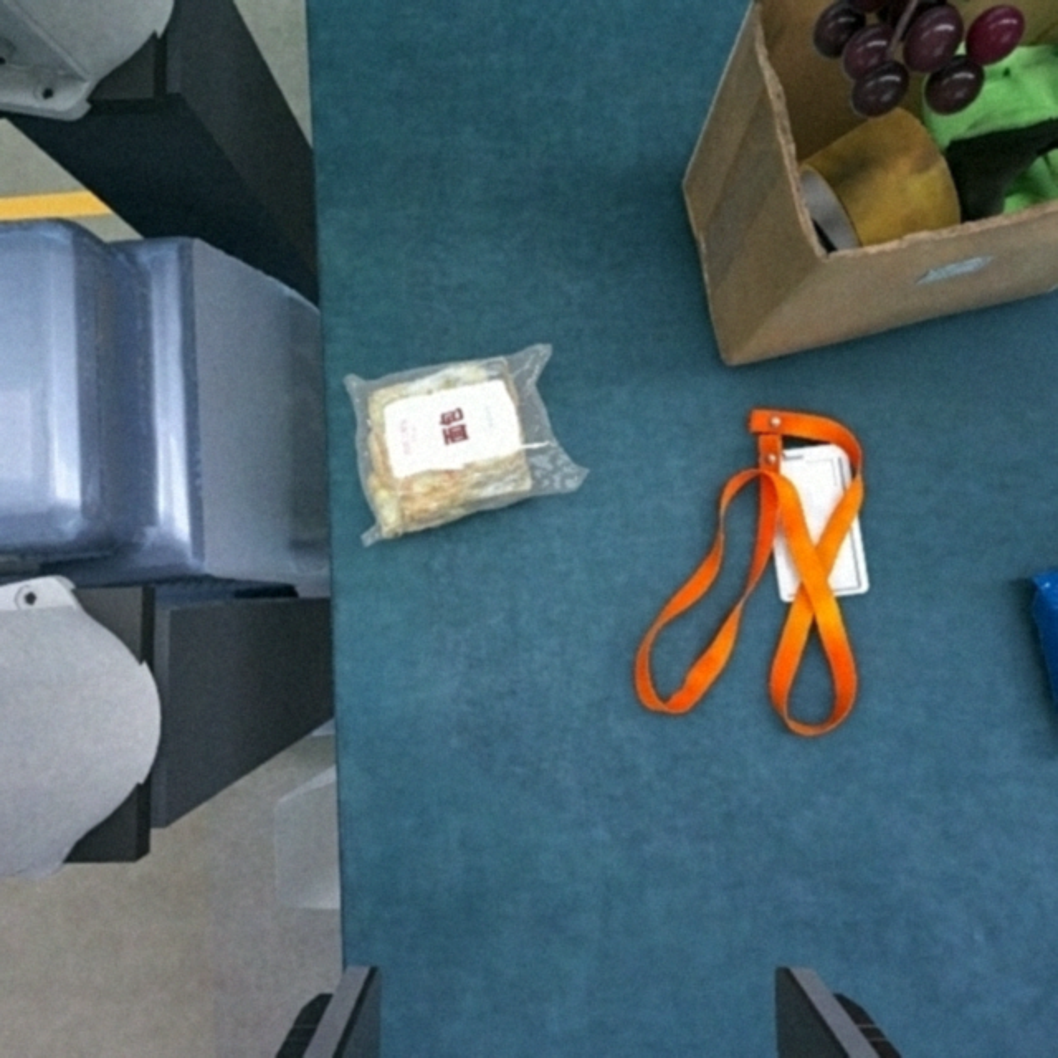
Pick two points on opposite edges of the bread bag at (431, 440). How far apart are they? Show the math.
Real size ≈ 11.7 cm
Opposite edges: (357, 460), (547, 410)
Size in the image = √((547 − 357)² + (460 − 410)²) = 196 px
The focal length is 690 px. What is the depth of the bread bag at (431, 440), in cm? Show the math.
Depth = focal length × real size ÷ size in the image = 690 × 11.7 ÷ 196 = 41.2 cm
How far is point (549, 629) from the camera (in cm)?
45.1
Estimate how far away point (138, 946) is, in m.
1.166
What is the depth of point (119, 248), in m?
0.522
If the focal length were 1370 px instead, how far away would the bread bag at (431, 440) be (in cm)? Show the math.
Depth = focal length × real size ÷ size in the image = 1370 × 11.7 ÷ 196 = 81.8 cm
